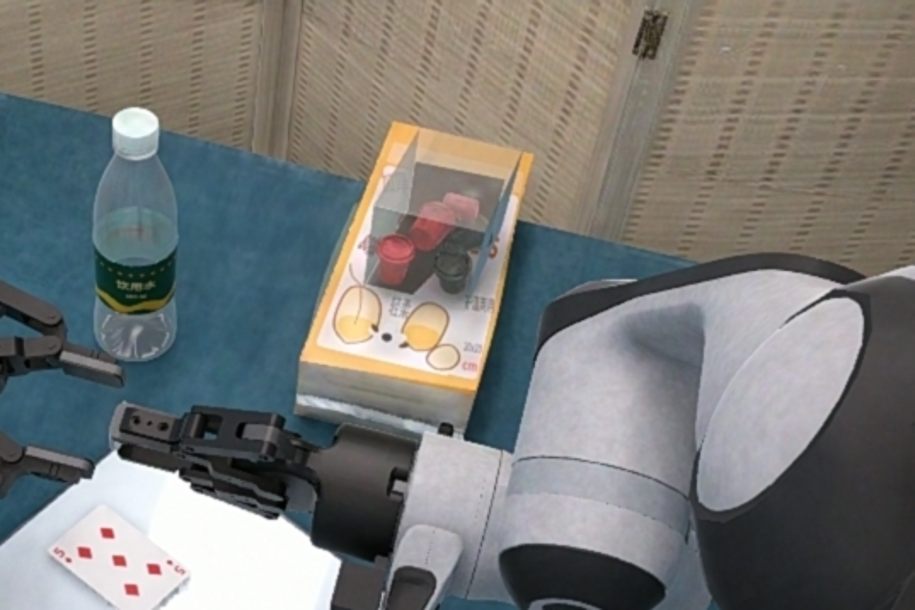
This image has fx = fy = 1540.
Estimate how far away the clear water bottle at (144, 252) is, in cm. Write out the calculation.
Real span ≈ 6.0 cm
Edge pixels: (93, 252), (177, 252)
Span in pixels = 177 - 93 = 84 px
Distance = focal length × real span / span in pixels = 1540 × 6.0 / 84 = 110.0 cm
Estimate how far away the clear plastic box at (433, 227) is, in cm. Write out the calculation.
Real span ≈ 12.9 cm
Edge pixels: (414, 299), (460, 134)
Span in pixels = √((460 - 414)² + (299 - 134)²) = 171 px
Distance = focal length × real span / span in pixels = 1540 × 12.9 / 171 = 116.2 cm
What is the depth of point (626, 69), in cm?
145.2
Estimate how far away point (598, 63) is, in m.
1.482
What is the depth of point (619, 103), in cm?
148.0
